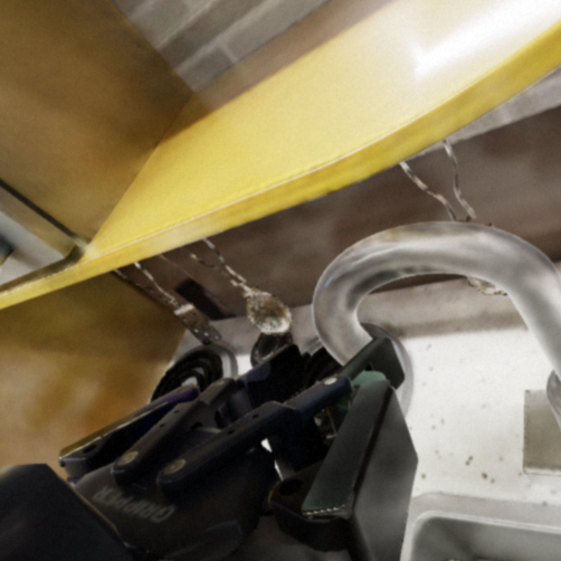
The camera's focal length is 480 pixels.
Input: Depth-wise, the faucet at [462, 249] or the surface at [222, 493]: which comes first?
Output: The surface at [222, 493] is in front.
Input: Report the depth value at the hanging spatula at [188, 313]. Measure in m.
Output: 0.464 m, roughly.
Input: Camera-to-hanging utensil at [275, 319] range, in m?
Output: It's roughly 0.419 m from the lens.
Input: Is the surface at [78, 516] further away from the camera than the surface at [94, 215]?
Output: Nope.
